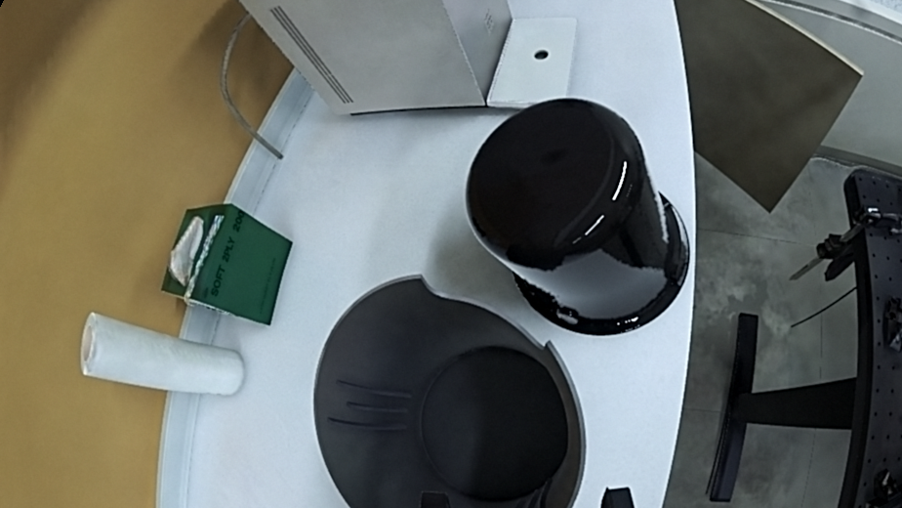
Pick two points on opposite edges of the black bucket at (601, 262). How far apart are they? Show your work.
Real size ≈ 11.3 cm
Opposite edges: (501, 261), (653, 179)
Apparent size = √((653 − 501)² + (261 − 179)²) = 173 px
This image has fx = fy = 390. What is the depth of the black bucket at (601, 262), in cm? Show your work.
Depth = focal length × real size / apparent size = 390 × 11.3 / 173 = 25.5 cm
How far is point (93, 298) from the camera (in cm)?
27.9
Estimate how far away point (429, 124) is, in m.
0.475
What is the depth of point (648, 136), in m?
0.394
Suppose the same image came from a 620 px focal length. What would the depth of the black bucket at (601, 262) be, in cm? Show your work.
Depth = focal length × real size / apparent size = 620 × 11.3 / 173 = 40.5 cm
